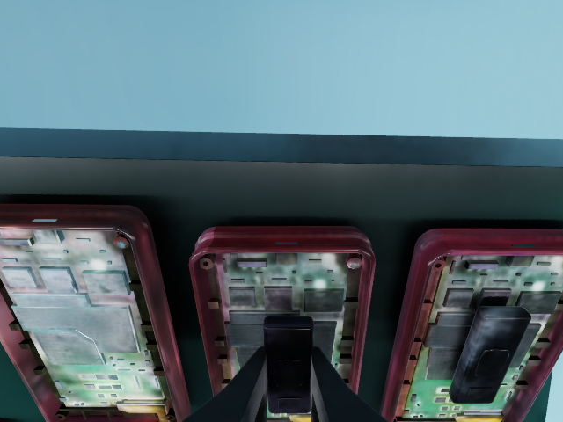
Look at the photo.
| far object the point at (386, 370) vs the point at (158, 167) | The point at (386, 370) |
| the point at (149, 319) distance from lens | 0.12 m |
| the dark rectangular block at (288, 347) depth value | 0.11 m |
| viewer distance to the point at (281, 195) | 0.11 m |
| true distance the point at (386, 370) to the dark rectangular block at (288, 347) | 0.07 m |
| camera range to the point at (193, 358) | 0.15 m |
| the point at (464, 367) distance to camera | 0.12 m |
| the point at (60, 237) camera range | 0.10 m |
